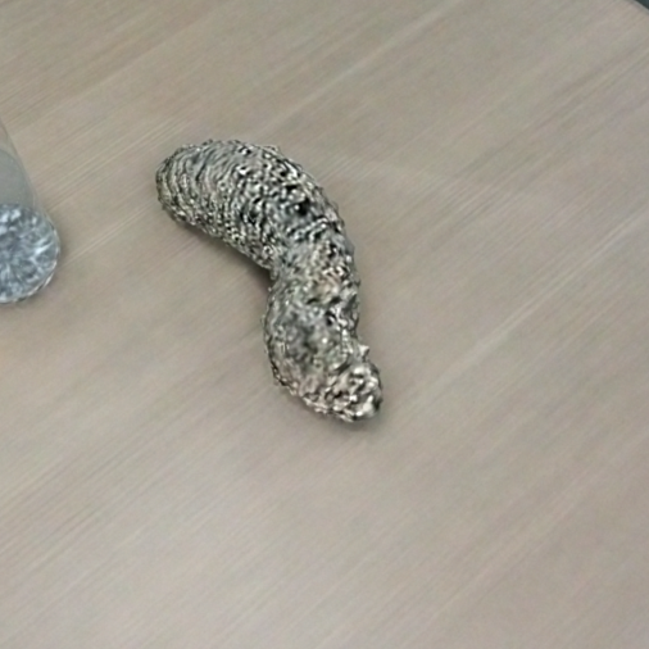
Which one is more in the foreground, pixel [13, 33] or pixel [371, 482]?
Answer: Pixel [371, 482]
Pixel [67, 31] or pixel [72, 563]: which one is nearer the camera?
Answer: Pixel [72, 563]
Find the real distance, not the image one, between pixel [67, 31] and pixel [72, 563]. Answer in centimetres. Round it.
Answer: 33 cm
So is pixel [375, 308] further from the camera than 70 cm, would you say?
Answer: No
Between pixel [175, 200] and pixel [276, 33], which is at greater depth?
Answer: Pixel [276, 33]
